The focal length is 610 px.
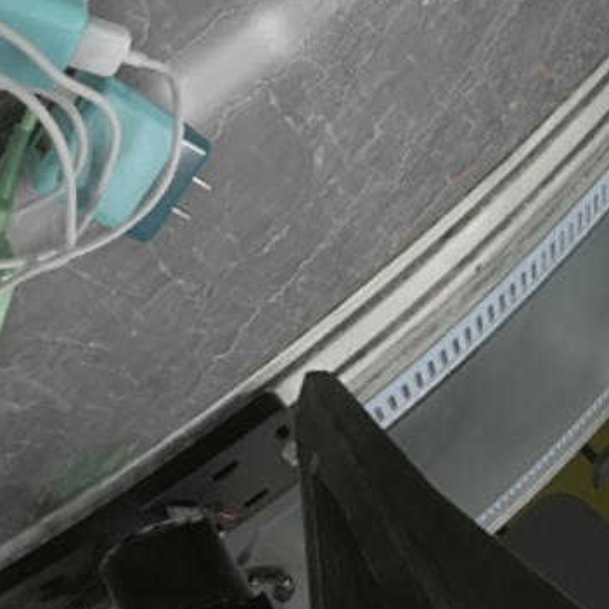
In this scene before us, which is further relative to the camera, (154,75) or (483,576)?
(154,75)

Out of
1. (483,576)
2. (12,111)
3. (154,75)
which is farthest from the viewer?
(154,75)

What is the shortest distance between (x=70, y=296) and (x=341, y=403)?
15.4cm

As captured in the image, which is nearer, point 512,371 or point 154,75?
point 154,75

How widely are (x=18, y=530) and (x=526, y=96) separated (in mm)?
354

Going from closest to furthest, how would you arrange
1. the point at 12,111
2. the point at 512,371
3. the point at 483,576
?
the point at 483,576 < the point at 12,111 < the point at 512,371

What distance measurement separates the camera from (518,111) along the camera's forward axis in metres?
0.31

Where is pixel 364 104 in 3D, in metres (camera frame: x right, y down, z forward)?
(0.027, -0.082, 0.247)

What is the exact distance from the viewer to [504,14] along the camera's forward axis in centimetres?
26.8

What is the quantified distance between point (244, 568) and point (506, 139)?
1.066 feet

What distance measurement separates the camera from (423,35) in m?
0.24

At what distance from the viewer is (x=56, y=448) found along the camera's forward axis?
257 millimetres

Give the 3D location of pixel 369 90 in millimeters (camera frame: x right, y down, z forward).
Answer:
(29, -88, 244)

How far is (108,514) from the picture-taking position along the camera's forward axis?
283 millimetres

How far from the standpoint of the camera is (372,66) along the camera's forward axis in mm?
238

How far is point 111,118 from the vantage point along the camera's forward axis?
0.489 ft

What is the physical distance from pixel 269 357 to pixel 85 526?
127mm

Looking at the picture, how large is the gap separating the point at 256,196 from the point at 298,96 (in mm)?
43

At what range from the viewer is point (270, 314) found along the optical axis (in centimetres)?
28.3

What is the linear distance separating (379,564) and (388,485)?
0.01 metres

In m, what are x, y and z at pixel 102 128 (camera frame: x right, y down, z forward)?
(-0.057, -0.050, 0.161)

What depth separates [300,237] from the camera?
0.27 metres

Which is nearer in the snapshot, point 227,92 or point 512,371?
point 227,92
